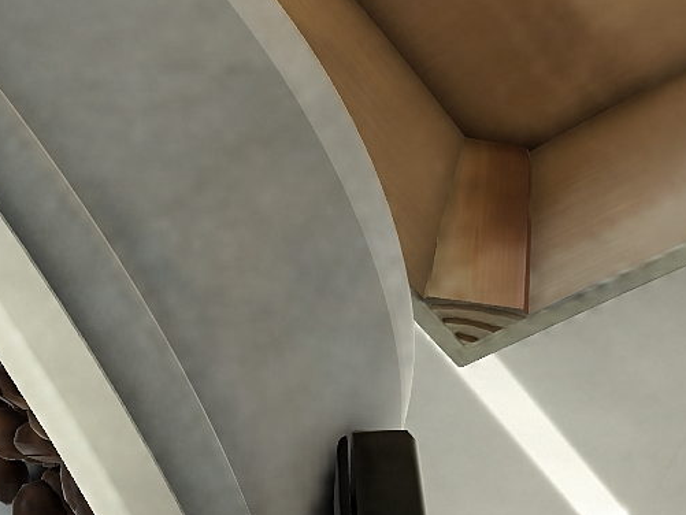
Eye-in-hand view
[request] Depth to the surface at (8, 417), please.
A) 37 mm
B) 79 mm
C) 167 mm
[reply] C
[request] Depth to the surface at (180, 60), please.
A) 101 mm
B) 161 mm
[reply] A
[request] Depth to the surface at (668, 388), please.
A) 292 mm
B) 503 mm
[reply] A
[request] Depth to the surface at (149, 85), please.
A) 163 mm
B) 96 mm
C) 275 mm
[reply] B
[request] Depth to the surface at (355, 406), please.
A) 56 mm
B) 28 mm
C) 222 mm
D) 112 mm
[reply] D
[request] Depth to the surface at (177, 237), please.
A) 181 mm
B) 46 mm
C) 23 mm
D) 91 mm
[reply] D
